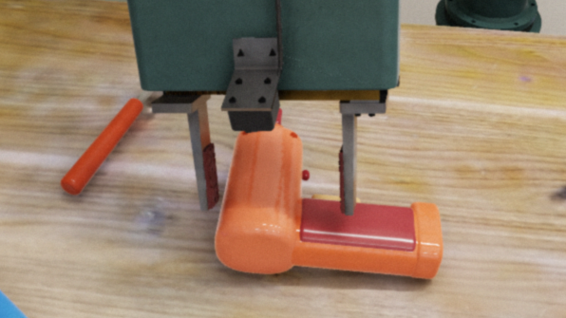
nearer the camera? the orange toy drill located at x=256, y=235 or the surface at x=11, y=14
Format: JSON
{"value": "orange toy drill located at x=256, y=235"}
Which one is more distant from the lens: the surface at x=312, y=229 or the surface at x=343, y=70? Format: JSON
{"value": "surface at x=312, y=229"}
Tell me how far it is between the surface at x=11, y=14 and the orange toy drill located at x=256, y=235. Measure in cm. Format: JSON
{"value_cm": 40.1}
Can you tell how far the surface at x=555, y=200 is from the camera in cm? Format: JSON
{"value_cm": 48.8}
